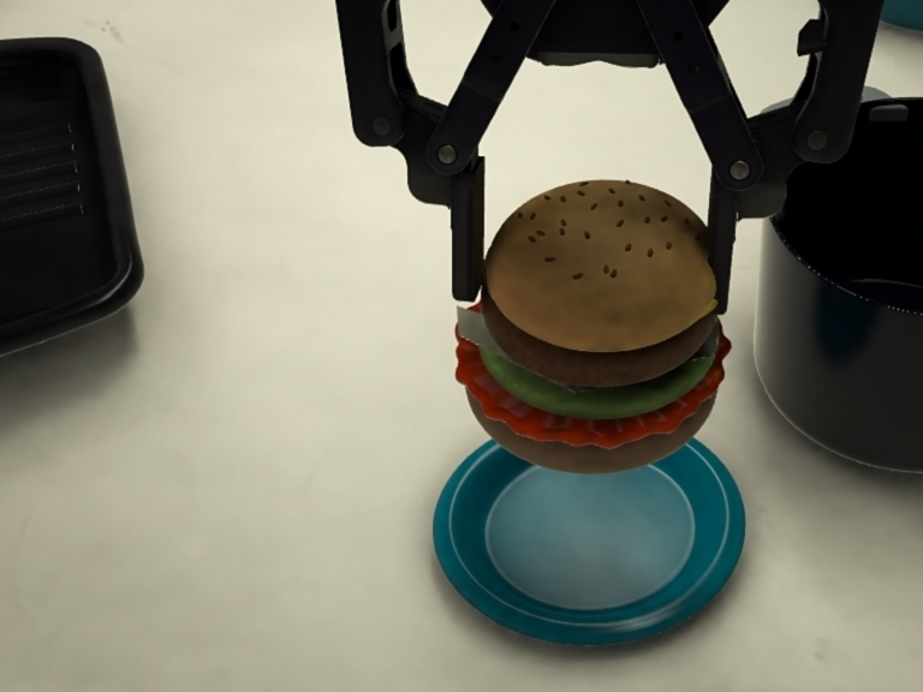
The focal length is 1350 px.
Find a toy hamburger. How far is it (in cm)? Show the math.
Location: (581, 389)
Edges: (557, 186), (616, 472)
Size in the image = sqrt((616 - 557)**2 + (472 - 186)**2) = 292 px
Actual size ~ 8.2 cm
Distance from the camera = focal length * actual size / size in the image = 1350 * 8.2 / 292 = 37.9 cm
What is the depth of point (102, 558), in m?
0.46
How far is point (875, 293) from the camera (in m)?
0.53
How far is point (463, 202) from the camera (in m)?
0.37
